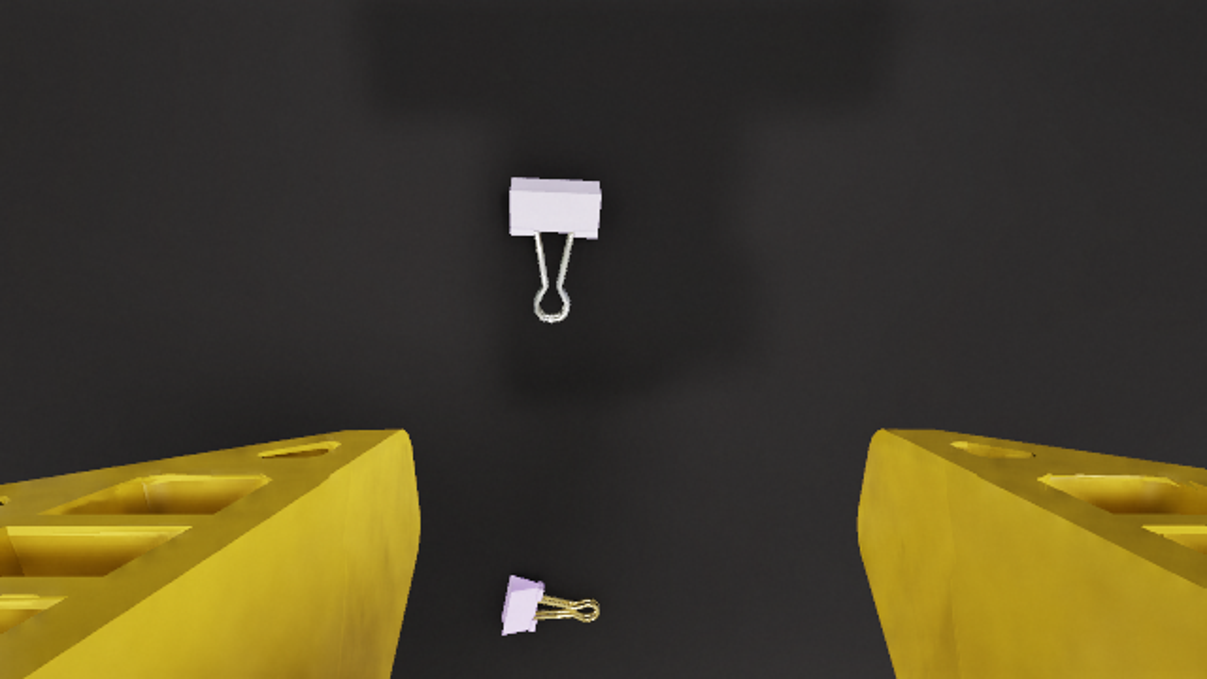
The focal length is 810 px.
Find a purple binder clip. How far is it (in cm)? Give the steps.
Position in the image: (566, 212)
Opposite edges: (549, 322), (556, 179)
Size in the image = √((556 - 549)² + (322 - 179)²) = 143 px
True size ≈ 3.4 cm
Depth = focal length × true size / size in the image = 810 × 3.4 / 143 = 19.3 cm
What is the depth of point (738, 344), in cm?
20.2
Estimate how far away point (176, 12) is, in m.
0.164
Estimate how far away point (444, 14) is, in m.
0.167
